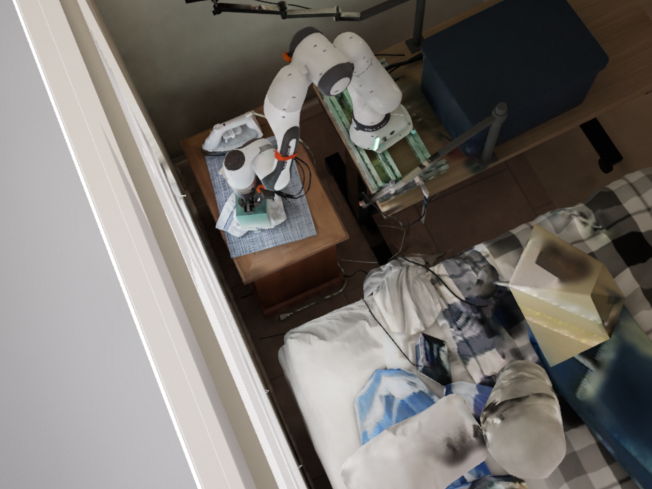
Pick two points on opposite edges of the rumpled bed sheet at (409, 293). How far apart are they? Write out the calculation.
Physical size: about 20.1 cm
Opposite edges: (379, 307), (431, 284)
Apparent size = sqrt((431 - 379)^2 + (307 - 284)^2) = 57 px
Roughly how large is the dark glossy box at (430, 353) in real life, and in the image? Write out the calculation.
Physical size: about 16.1 cm
Opposite edges: (428, 334), (435, 381)
Apparent size = sqrt((435 - 428)^2 + (381 - 334)^2) = 48 px
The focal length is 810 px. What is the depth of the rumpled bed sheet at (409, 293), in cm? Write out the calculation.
Depth = focal length * physical size / apparent size = 810 * 20.1 / 57 = 285.6 cm
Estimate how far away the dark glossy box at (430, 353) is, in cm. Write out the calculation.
Depth = focal length * physical size / apparent size = 810 * 16.1 / 48 = 271.7 cm
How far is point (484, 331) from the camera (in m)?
2.78
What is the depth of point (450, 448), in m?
2.46
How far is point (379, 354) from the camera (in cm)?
281.5
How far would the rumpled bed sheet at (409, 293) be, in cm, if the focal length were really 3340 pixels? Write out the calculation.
Depth = focal length * physical size / apparent size = 3340 * 20.1 / 57 = 1177.8 cm
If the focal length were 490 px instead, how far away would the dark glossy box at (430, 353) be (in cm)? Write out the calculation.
Depth = focal length * physical size / apparent size = 490 * 16.1 / 48 = 164.4 cm
